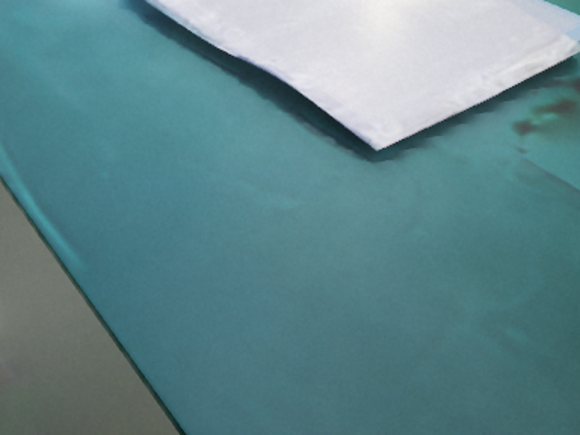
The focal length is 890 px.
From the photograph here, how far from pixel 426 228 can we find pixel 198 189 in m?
0.081

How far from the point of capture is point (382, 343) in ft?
0.839

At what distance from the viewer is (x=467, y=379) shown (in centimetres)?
24.5

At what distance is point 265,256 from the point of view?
286 millimetres

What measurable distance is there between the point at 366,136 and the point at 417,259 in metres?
0.061

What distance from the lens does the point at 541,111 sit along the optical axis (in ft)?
1.145

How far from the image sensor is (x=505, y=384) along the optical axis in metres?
0.243

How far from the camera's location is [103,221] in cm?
30.2

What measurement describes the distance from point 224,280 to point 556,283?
10.3 cm

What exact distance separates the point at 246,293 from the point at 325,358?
3.6 centimetres

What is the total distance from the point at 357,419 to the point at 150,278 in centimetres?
8.3

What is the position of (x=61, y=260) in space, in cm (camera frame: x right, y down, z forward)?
(-7.4, 1.4, 28.7)

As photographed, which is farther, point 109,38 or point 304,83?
point 109,38

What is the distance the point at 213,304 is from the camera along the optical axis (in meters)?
0.270

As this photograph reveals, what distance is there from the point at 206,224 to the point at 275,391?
0.076 meters

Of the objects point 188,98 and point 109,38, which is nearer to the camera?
point 188,98

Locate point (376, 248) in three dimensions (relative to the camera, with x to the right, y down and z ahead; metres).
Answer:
(0.028, 0.010, 0.288)

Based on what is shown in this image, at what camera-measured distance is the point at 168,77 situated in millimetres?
375

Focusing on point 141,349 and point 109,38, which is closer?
point 141,349

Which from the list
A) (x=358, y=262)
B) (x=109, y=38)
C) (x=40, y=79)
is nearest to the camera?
(x=358, y=262)

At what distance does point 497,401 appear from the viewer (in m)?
0.239

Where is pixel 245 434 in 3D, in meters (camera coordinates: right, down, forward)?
(-0.012, 0.057, 0.232)

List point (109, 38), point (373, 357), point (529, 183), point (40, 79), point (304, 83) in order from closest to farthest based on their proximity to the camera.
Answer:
1. point (373, 357)
2. point (529, 183)
3. point (304, 83)
4. point (40, 79)
5. point (109, 38)
